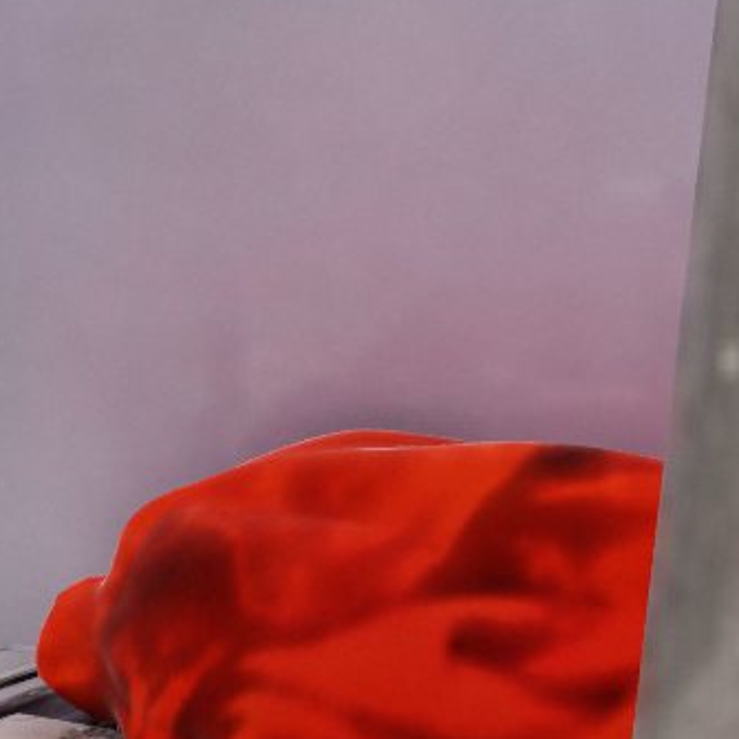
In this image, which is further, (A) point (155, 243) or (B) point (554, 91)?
(A) point (155, 243)

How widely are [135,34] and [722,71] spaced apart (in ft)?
1.030

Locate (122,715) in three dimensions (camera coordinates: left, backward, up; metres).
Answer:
(0.058, -0.289, -0.082)

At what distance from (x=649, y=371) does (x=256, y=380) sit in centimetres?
11.6

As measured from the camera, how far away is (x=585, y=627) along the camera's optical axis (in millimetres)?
227

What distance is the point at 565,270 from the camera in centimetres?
32.9

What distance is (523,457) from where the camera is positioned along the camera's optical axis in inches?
10.68

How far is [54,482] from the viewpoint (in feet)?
1.305

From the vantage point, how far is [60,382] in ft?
1.302

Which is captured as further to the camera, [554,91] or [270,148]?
[270,148]

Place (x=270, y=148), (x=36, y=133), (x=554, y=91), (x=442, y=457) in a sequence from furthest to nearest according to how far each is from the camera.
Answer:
(x=36, y=133)
(x=270, y=148)
(x=554, y=91)
(x=442, y=457)

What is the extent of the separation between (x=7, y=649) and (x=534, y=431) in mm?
188

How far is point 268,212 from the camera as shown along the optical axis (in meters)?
0.366

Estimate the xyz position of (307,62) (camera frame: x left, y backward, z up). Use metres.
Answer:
(0.017, -0.362, 0.087)

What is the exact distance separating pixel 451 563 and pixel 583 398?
0.300ft

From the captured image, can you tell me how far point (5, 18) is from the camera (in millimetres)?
406

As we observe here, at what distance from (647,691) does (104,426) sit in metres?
0.309

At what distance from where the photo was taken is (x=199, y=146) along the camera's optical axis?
376 millimetres

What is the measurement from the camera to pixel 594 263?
0.326m

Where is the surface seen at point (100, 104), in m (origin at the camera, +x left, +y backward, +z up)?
(0.083, -0.391, 0.081)

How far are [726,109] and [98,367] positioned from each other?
315 mm

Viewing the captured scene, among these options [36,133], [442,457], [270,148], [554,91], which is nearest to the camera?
[442,457]
